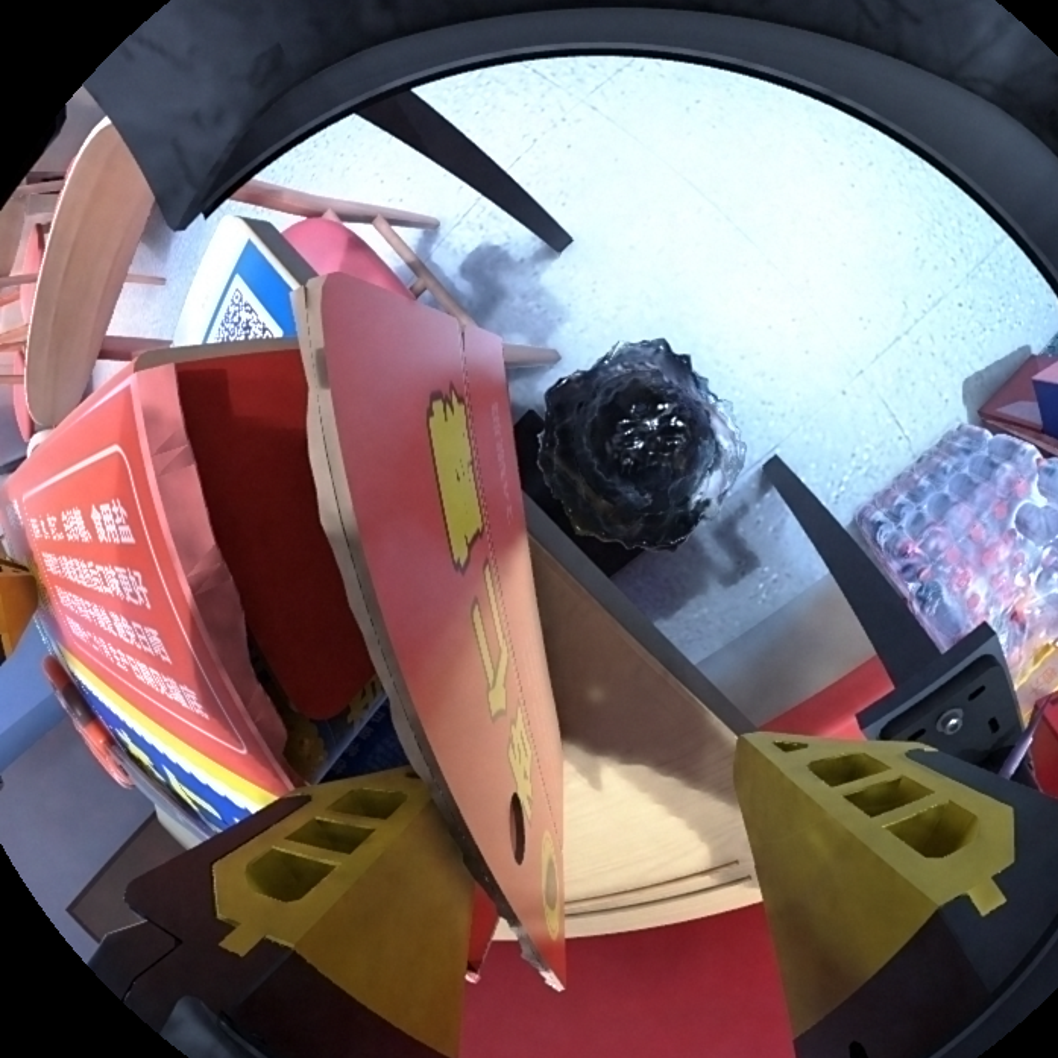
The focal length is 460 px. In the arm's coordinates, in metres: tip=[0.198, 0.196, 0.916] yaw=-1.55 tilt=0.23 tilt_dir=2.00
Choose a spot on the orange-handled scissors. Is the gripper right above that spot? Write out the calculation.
Orange-handled scissors: at (122, 761)
Going straight down, the gripper lands at: (673, 399)
Gap right in the image ≈ -0.223 m
Gap up in the image ≈ -0.048 m
Image right, in the arm's axes = (cos(yaw), sin(yaw)) = (cos(-1.55), sin(-1.55)) = (0.021, -1.000)
Image up, in the arm's axes = (-sin(yaw), cos(yaw)) = (1.000, 0.021)
Move = gap right × image right + gap up × image up = -0.223 × (0.021, -1.000) + (-0.048) × (1.000, 0.021) = (-0.053, 0.222) m
Target = tip + move = (0.198, 0.196) + (-0.053, 0.222) = (0.145, 0.418) m
Distance to move = √((-0.053)² + 0.222²) = 0.228 m
Lined up (within 0.02 m)? 0.228 ≥ 0.02, so no
